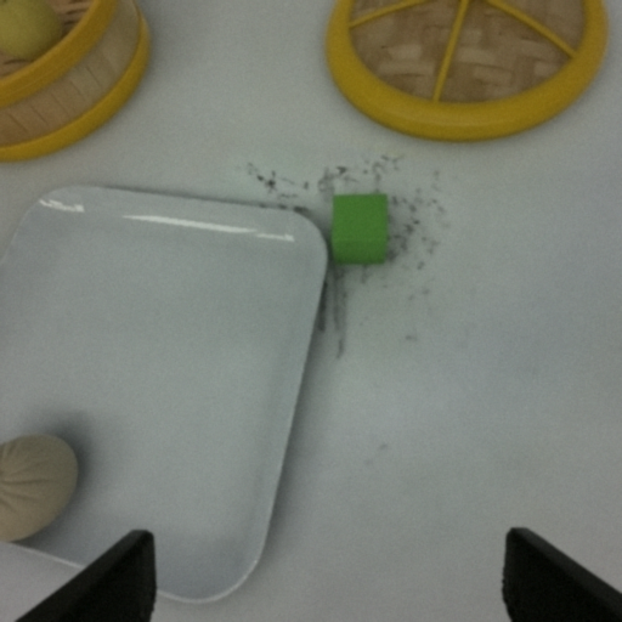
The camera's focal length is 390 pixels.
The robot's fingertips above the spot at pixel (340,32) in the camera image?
No
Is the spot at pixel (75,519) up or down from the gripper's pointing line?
Down
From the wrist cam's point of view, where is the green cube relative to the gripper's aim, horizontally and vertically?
Right 2.7 cm / up 9.5 cm
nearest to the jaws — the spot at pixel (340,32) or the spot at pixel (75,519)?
The spot at pixel (75,519)
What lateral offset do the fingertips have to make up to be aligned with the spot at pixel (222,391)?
Left 6.0 cm
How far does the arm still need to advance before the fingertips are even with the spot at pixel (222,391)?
14.0 cm
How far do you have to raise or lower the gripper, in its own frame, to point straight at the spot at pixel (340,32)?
Up 25.9 cm
